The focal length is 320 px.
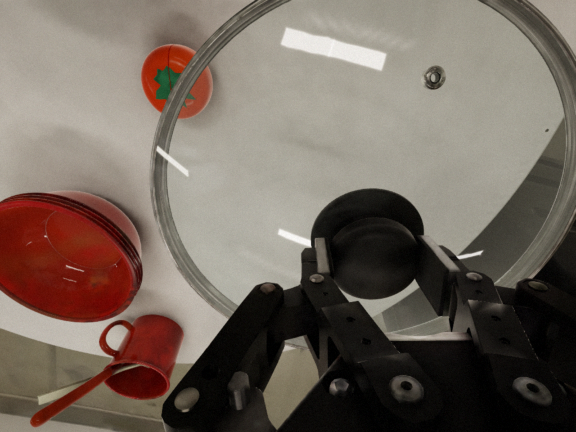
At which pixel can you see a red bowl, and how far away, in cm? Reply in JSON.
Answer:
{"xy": [81, 266], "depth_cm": 40.0}

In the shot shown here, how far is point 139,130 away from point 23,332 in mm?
405

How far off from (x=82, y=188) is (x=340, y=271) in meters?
0.337

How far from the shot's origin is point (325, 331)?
0.318 feet

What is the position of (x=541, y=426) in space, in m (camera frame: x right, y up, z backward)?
(0.047, -0.039, -0.060)

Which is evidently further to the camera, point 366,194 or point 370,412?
point 366,194

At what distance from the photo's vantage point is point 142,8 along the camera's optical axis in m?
0.275

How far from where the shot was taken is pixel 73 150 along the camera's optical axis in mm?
342

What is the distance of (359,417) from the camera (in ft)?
0.234

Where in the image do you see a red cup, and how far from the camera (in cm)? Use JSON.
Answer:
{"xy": [156, 336], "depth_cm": 43.9}

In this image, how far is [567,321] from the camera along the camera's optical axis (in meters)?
0.097

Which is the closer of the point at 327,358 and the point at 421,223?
the point at 327,358

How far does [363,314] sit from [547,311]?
0.061 m

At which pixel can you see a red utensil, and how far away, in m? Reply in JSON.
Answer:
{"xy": [44, 415], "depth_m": 0.332}

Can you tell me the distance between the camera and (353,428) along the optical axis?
6.9cm

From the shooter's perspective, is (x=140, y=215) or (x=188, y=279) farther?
(x=140, y=215)

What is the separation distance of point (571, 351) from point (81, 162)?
41.0 centimetres

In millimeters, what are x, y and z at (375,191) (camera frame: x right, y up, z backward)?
(43, 12, -160)

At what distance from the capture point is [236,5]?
272mm

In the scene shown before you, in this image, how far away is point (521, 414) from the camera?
0.062 metres
